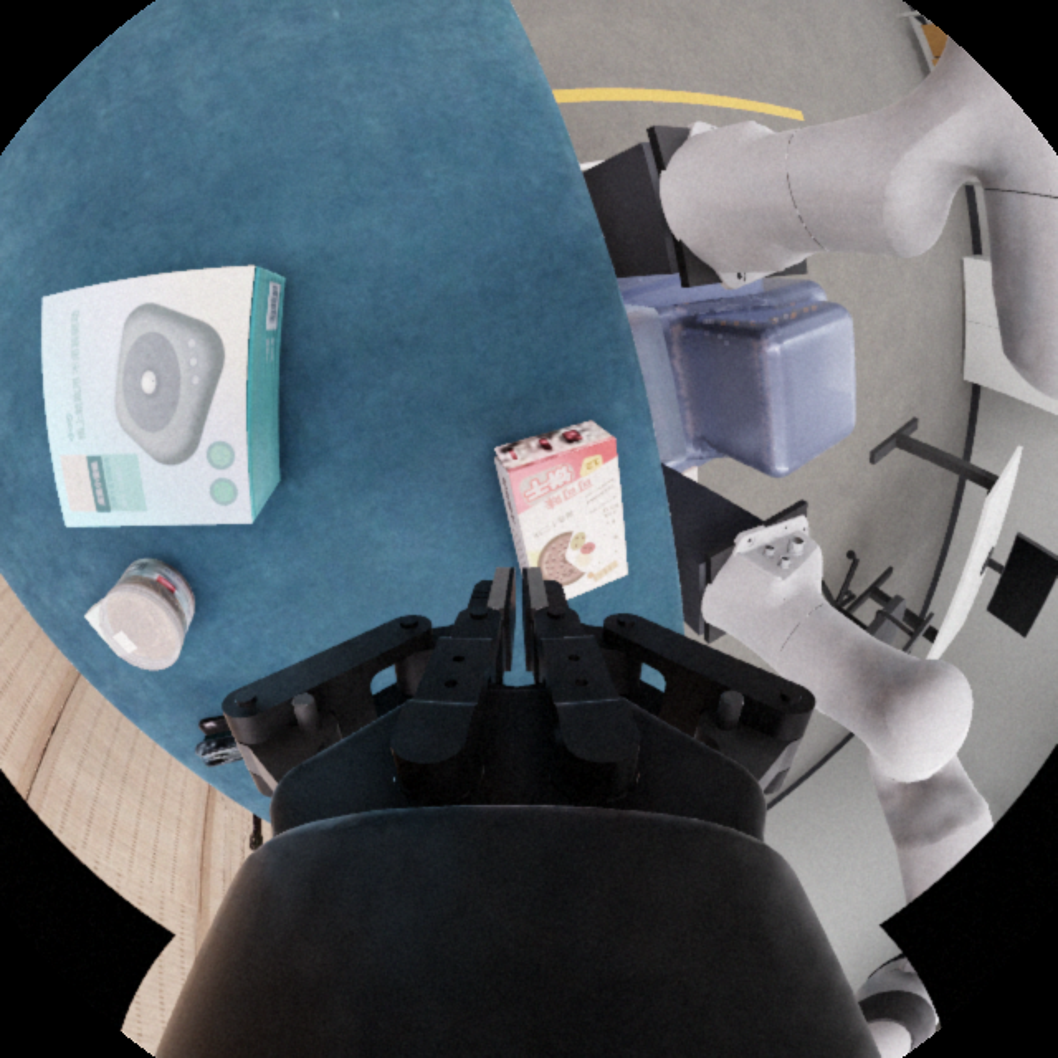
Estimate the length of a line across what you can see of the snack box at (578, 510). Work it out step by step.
True size ≈ 10.5 cm
Opposite edges: (511, 526), (621, 500)
Size in the image = √((621 − 511)² + (526 − 500)²) = 113 px
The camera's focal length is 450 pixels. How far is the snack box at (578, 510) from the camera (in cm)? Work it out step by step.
Depth = focal length × true size ÷ size in the image = 450 × 10.5 ÷ 113 = 41.8 cm
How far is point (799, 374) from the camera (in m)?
0.44
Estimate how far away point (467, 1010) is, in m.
0.01
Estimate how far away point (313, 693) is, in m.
0.08
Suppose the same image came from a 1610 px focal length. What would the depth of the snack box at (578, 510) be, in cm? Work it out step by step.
Depth = focal length × true size ÷ size in the image = 1610 × 10.5 ÷ 113 = 149.6 cm
